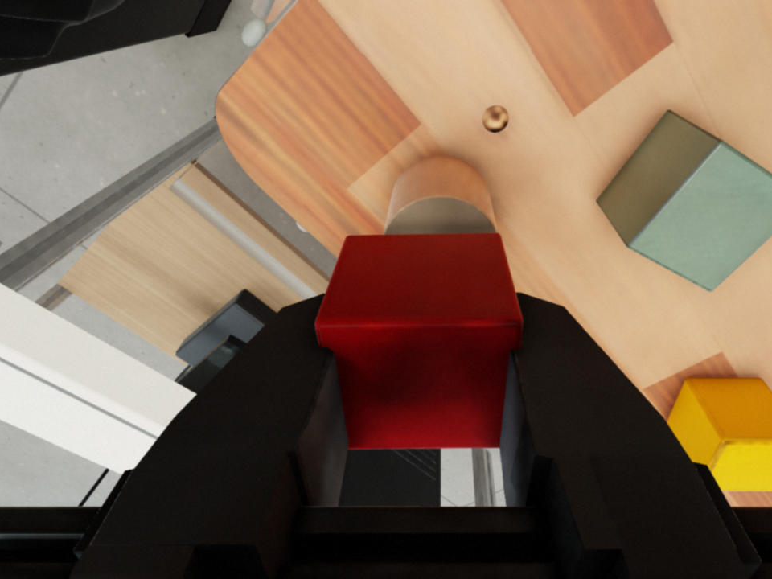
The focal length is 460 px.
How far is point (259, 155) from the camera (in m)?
0.129
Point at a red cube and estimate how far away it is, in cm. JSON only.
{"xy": [394, 330], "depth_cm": 6.6}
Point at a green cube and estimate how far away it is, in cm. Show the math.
Location: (664, 188)
Edges: (626, 160), (757, 249)
Apparent size = √((757 - 626)² + (249 - 160)²) = 158 px
True size ≈ 3.9 cm
Depth = focal length · true size / apparent size = 460 · 3.9 / 158 = 11.4 cm
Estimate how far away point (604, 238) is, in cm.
14.3
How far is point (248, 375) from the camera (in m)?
0.062
